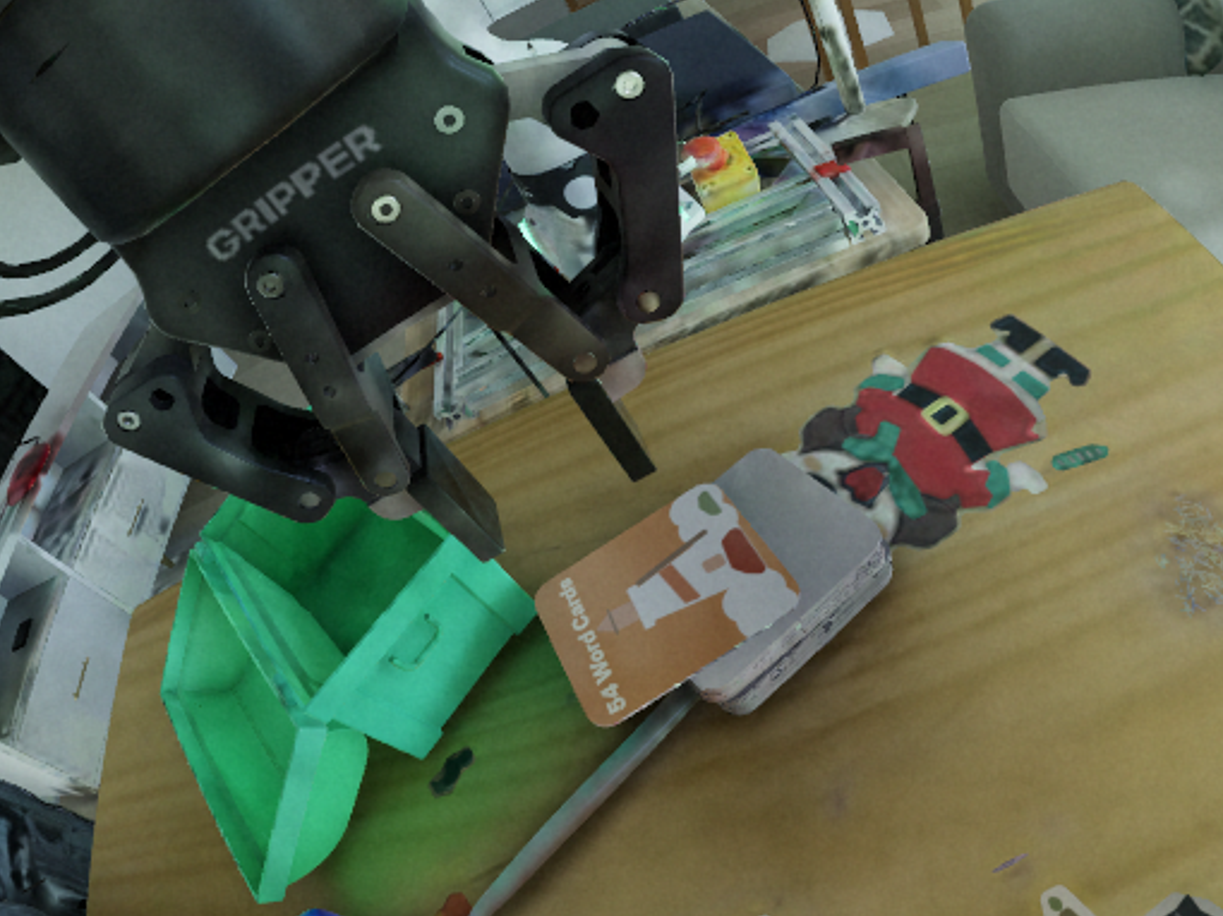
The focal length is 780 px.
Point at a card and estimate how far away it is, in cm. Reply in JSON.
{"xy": [598, 629], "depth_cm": 23.2}
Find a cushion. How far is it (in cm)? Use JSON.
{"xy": [1202, 32], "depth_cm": 108.6}
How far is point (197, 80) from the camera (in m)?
0.08
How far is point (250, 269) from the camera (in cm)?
12.0
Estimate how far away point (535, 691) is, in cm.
26.6
